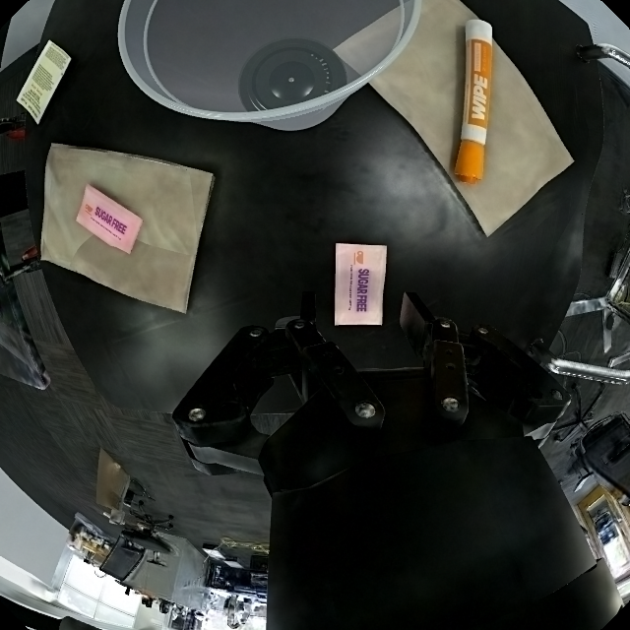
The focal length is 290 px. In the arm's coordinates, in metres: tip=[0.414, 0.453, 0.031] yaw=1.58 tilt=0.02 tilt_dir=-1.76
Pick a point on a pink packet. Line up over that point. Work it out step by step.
Pink packet: at (368, 272)
Going straight down, the gripper lands at: (352, 284)
Error right in the image ≈ 0.011 m
Error up in the image ≈ 0.009 m
Image right, in the arm's axes = (cos(yaw), sin(yaw)) = (cos(1.58), sin(1.58)) = (-0.009, 1.000)
Image up, in the arm's axes = (-sin(yaw), cos(yaw)) = (-1.000, -0.009)
Move = error right × image right + error up × image up = 0.011 × (-0.009, 1.000) + 0.009 × (-1.000, -0.009) = (-0.009, 0.011) m
Target = tip + move = (0.414, 0.453) + (-0.009, 0.011) = (0.405, 0.464) m
Length of the move = √((-0.009)² + 0.011²) = 0.014 m
Lined up already (within 0.02 m)? 0.014 < 0.02, so yes
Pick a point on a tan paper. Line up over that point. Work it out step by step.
Tan paper: at (161, 266)
Going straight down, the gripper lands at: (352, 284)
Error right in the image ≈ -0.139 m
Error up in the image ≈ 0.016 m
Image right, in the arm's axes = (cos(yaw), sin(yaw)) = (cos(1.58), sin(1.58)) = (-0.009, 1.000)
Image up, in the arm's axes = (-sin(yaw), cos(yaw)) = (-1.000, -0.009)
Move = error right × image right + error up × image up = -0.139 × (-0.009, 1.000) + 0.016 × (-1.000, -0.009) = (-0.015, -0.139) m
Target = tip + move = (0.414, 0.453) + (-0.015, -0.139) = (0.399, 0.314) m
Length of the move = √((-0.015)² + (-0.139)²) = 0.140 m
Lined up already (within 0.02 m)? 0.140 ≥ 0.02, so no
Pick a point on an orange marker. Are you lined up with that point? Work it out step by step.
Orange marker: at (473, 95)
Going straight down, the gripper lands at: (352, 284)
Error right in the image ≈ 0.071 m
Error up in the image ≈ 0.135 m
Image right, in the arm's axes = (cos(yaw), sin(yaw)) = (cos(1.58), sin(1.58)) = (-0.009, 1.000)
Image up, in the arm's axes = (-sin(yaw), cos(yaw)) = (-1.000, -0.009)
Move = error right × image right + error up × image up = 0.071 × (-0.009, 1.000) + 0.135 × (-1.000, -0.009) = (-0.136, 0.070) m
Target = tip + move = (0.414, 0.453) + (-0.136, 0.070) = (0.278, 0.523) m
Length of the move = √((-0.136)² + 0.070²) = 0.153 m
Lined up (within 0.02 m)? 0.153 ≥ 0.02, so no
